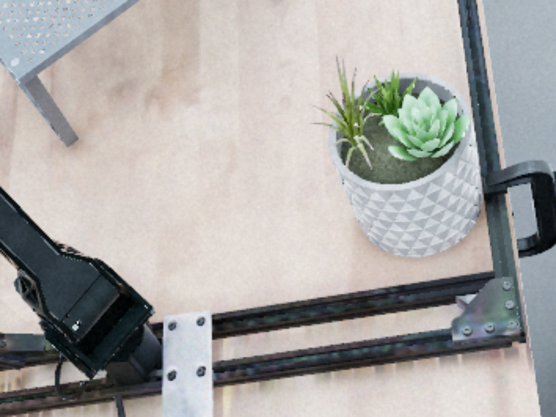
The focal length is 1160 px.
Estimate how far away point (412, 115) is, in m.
1.024
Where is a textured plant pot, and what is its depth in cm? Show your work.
Pixel: (409, 169)
Endpoints: (372, 81), (454, 245)
Size in pixels = √((454 - 372)² + (245 - 81)²) = 183 px
Real size ≈ 17.6 cm
Distance = focal length · real size / size in pixels = 1160 · 17.6 / 183 = 111.6 cm
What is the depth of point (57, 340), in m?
1.072
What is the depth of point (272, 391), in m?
1.125
